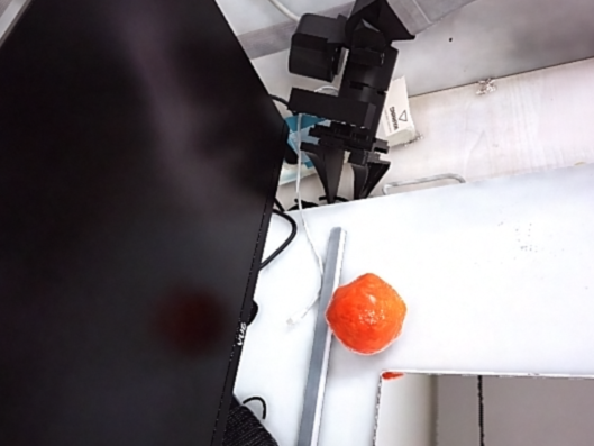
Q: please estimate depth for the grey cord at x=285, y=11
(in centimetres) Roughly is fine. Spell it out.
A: seventy-six centimetres
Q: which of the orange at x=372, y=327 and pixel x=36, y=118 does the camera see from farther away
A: the orange at x=372, y=327
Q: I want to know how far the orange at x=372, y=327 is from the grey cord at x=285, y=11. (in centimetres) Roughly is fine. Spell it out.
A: forty-four centimetres
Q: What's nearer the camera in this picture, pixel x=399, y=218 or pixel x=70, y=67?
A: pixel x=70, y=67
